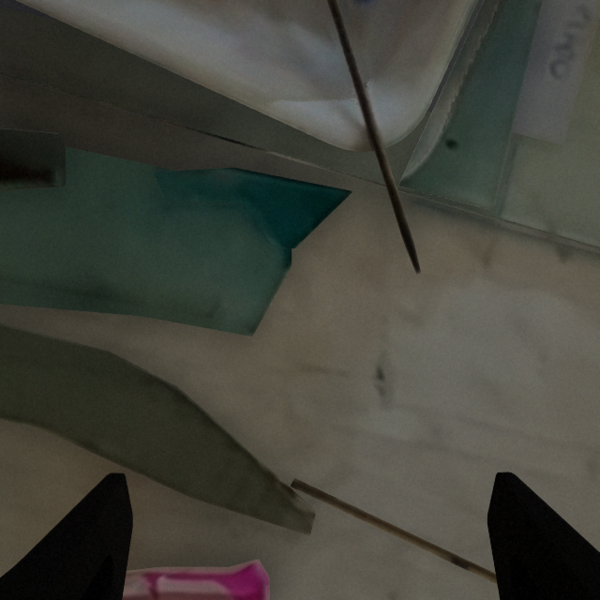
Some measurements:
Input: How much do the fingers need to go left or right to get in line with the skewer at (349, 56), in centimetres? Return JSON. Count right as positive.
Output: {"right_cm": 1.2}
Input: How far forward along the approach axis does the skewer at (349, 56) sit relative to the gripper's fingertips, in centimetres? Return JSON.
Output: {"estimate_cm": 11.1}
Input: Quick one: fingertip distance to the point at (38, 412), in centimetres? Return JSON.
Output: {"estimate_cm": 13.1}
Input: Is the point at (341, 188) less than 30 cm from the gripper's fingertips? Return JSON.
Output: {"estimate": true}
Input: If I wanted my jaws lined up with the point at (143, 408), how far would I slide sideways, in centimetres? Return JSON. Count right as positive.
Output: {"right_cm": -5.5}
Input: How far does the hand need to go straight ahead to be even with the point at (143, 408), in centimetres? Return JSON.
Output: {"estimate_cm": 8.2}
